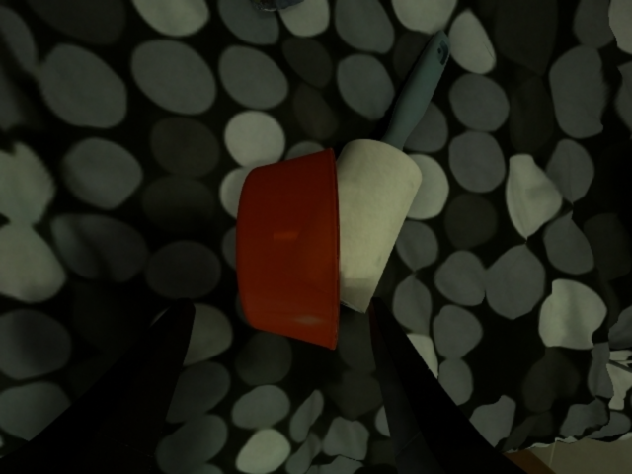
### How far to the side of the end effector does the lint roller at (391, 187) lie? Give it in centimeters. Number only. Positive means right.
+6.2

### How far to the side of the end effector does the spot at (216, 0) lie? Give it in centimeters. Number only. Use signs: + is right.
-4.8

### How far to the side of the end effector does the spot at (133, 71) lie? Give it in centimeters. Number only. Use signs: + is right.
-9.5

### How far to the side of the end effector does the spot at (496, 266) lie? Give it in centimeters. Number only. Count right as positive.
+18.3

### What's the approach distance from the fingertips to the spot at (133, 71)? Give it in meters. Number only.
0.120

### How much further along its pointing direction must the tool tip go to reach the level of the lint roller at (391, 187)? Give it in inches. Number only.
3.0

